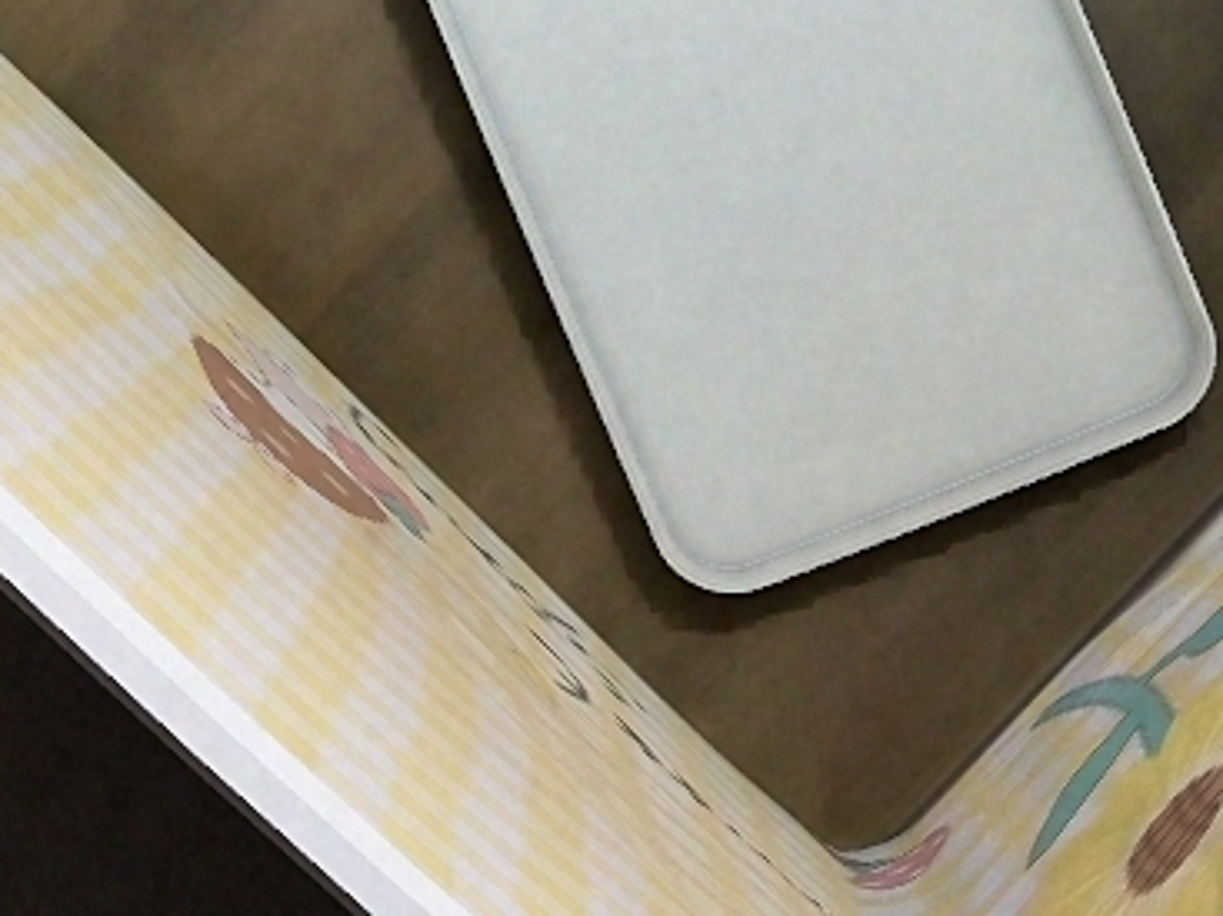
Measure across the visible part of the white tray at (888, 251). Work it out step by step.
Real span ≈ 21.9 cm
Opposite edges: (527, 238), (1082, 7)
Span in the image = sqrt((1082 - 527)^2 + (238 - 7)^2) = 601 px
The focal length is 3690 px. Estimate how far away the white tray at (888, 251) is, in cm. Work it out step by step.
Depth = focal length * real span / span in the image = 3690 * 21.9 / 601 = 134.5 cm
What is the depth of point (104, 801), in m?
2.182
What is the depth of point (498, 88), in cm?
136.7
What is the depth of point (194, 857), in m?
2.176
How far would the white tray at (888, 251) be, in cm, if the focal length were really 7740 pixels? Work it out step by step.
Depth = focal length * real span / span in the image = 7740 * 21.9 / 601 = 282.0 cm
